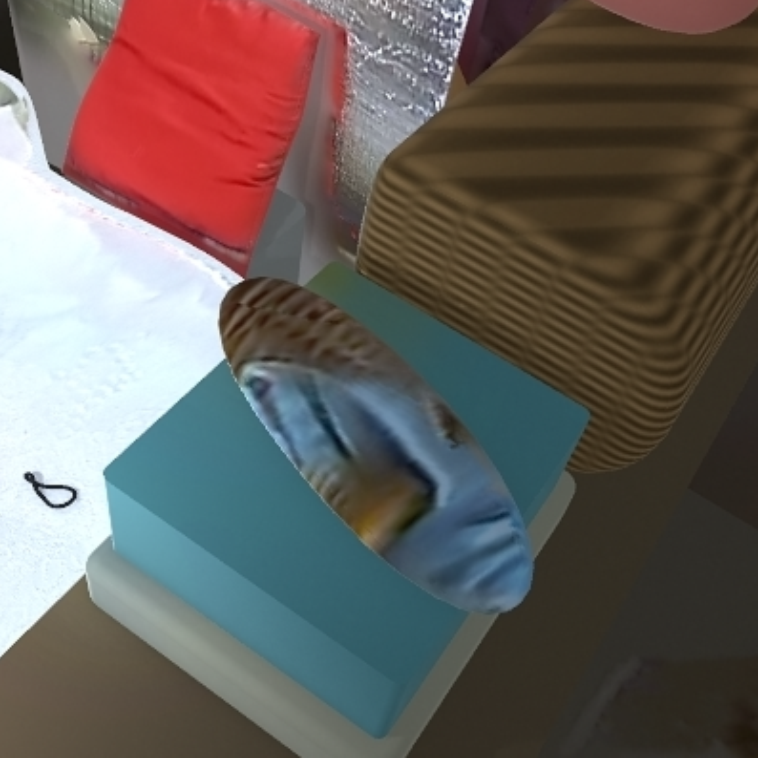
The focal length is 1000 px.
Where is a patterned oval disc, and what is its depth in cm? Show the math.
Location: (302, 380)
Endpoints: (231, 286), (523, 599)
Apparent size = sqrt((523 - 231)**2 + (599 - 286)**2) = 428 px
Real size ~ 38.9 cm
Distance = focal length * real size / apparent size = 1000 * 38.9 / 428 = 90.9 cm
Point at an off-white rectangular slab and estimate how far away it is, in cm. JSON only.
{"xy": [207, 650], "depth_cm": 88.1}
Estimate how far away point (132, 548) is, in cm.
89.3
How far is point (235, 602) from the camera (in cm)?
83.7
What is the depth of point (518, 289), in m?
0.96
